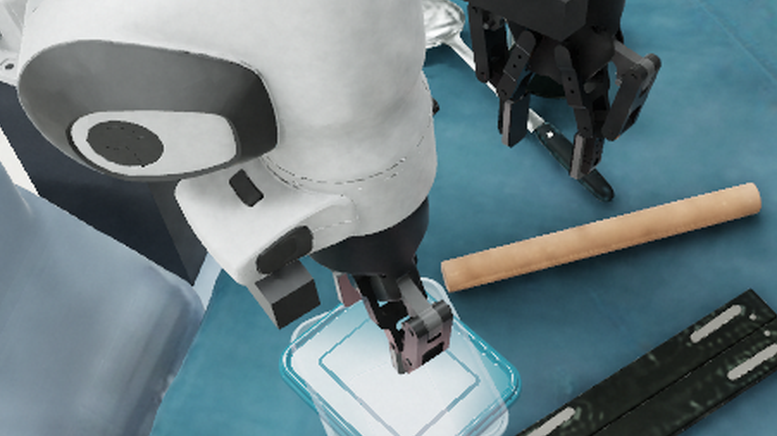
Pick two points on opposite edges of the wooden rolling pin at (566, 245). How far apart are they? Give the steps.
Real size ≈ 25.0 cm
Endpoints: (444, 277), (759, 196)
Size in pixels = √((759 − 444)² + (277 − 196)²) = 325 px
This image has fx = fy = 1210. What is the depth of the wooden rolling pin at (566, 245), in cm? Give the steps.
Distance from the camera = focal length × real size / size in pixels = 1210 × 25.0 / 325 = 93.1 cm
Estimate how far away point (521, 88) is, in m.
0.833
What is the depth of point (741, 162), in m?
0.975
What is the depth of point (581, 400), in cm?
85.0
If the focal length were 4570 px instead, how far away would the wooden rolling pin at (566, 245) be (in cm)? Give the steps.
Distance from the camera = focal length × real size / size in pixels = 4570 × 25.0 / 325 = 351.5 cm
